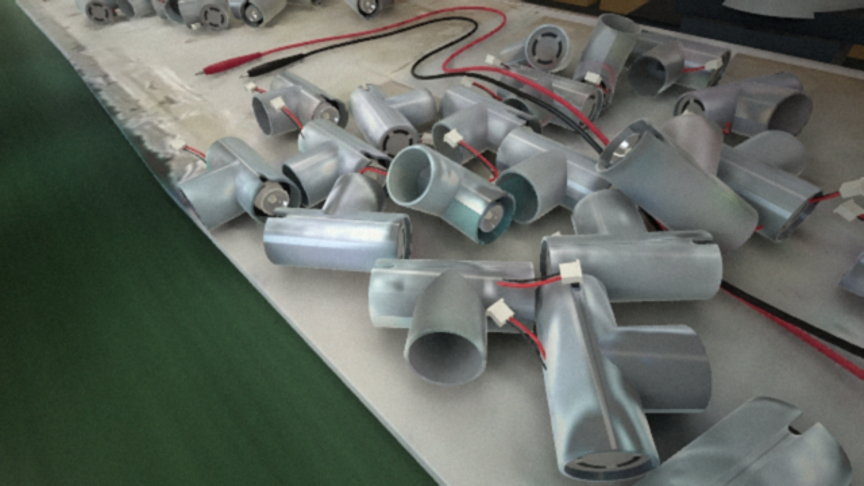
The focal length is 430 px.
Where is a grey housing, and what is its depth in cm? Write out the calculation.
Location: (235, 191)
Endpoints: (178, 185), (284, 174)
Apparent span = √((284 - 178)² + (185 - 174)²) = 107 px
True span ≈ 6.3 cm
Distance = focal length · true span / apparent span = 430 · 6.3 / 107 = 25.3 cm
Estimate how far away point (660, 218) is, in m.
0.214
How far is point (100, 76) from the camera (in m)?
0.483
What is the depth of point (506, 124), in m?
0.281
